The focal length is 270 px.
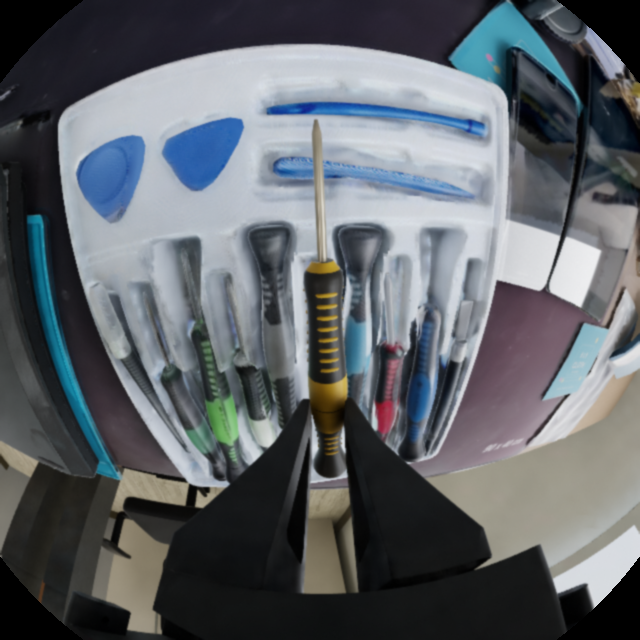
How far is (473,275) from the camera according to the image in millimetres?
116

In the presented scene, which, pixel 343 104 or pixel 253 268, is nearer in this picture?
pixel 343 104

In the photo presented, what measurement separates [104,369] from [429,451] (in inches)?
8.81

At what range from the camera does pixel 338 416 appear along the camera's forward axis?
10.1cm

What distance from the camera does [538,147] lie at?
93mm

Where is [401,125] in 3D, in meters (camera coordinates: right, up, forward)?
(0.029, 0.070, 0.078)

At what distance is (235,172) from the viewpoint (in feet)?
0.263

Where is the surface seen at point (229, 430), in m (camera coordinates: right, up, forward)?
(-0.046, -0.056, 0.126)

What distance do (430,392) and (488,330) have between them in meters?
0.063

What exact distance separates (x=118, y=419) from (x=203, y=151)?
0.180 m

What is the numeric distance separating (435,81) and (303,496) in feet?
0.525

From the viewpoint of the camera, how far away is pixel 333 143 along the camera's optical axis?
0.080 meters

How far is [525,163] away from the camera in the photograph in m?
0.097

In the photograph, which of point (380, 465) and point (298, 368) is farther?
point (298, 368)

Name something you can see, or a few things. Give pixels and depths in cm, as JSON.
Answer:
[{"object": "black white screwdriver", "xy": [259, 426], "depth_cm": 13.6}, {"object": "dark green screwdriver", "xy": [199, 427], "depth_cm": 13.2}, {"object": "bright green screwdriver", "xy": [224, 417], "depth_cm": 12.3}]

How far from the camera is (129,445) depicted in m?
0.162

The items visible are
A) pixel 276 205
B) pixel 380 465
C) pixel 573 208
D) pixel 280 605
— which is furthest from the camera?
pixel 573 208

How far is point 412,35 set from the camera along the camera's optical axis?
0.234ft
